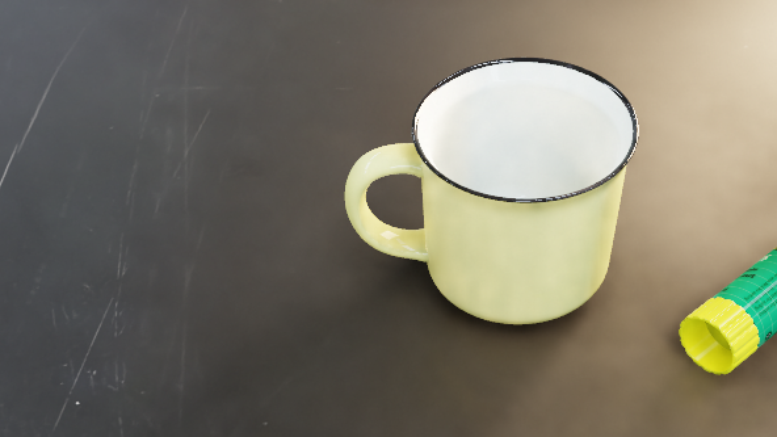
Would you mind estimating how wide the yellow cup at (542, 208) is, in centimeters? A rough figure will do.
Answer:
11
